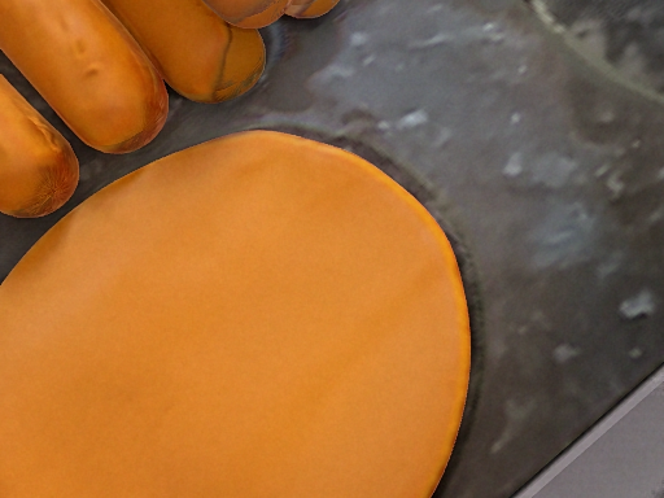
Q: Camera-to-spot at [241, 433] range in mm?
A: 242
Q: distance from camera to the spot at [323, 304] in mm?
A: 253
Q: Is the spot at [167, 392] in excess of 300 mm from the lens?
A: No.
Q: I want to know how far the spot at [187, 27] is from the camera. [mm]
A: 277
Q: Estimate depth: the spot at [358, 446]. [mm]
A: 235
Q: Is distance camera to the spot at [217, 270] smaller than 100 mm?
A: No.
